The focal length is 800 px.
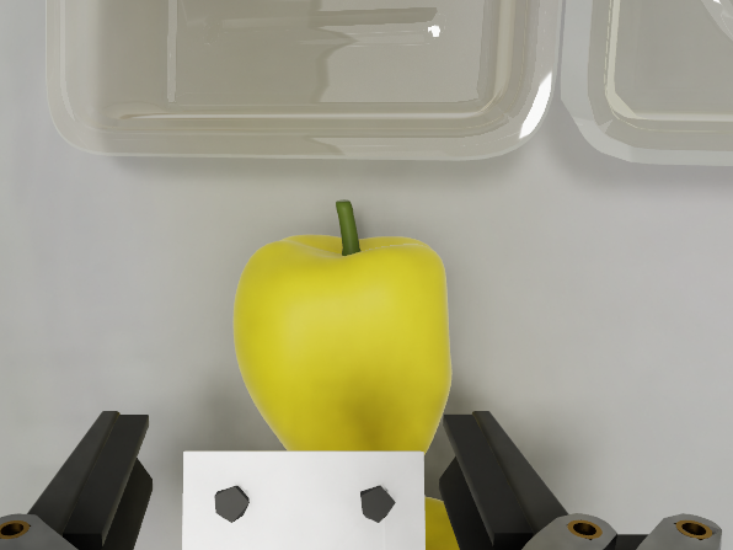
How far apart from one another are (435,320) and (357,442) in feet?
0.163

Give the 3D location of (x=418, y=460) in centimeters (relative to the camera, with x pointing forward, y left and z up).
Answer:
(9.0, -0.6, -2.1)

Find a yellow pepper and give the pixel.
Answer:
(324, 315)

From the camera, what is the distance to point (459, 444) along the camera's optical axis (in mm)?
189

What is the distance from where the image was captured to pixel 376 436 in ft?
0.830

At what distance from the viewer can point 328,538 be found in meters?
0.087

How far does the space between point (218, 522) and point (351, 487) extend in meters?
0.015

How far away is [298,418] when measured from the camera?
244 mm

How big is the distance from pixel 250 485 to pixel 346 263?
15.6cm

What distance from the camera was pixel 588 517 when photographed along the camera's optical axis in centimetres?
15.1

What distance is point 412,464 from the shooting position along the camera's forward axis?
0.090m

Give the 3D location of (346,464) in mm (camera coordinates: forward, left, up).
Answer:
(89, 2, -21)

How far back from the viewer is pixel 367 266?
237 mm

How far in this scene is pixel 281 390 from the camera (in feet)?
0.780
